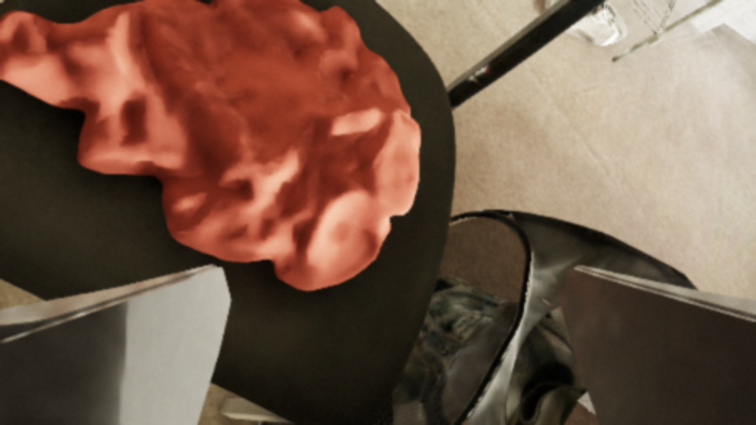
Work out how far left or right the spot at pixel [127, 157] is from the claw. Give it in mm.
Left by 189 mm.
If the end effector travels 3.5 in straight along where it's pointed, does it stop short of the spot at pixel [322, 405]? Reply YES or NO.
YES.
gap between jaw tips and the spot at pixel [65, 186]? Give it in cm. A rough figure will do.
42 cm.
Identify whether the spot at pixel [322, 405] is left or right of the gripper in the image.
Left.
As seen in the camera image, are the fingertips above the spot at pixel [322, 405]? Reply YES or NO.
YES.
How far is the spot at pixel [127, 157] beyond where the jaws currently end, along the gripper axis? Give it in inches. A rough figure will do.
10 in.
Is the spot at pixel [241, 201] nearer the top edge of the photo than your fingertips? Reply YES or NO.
YES.
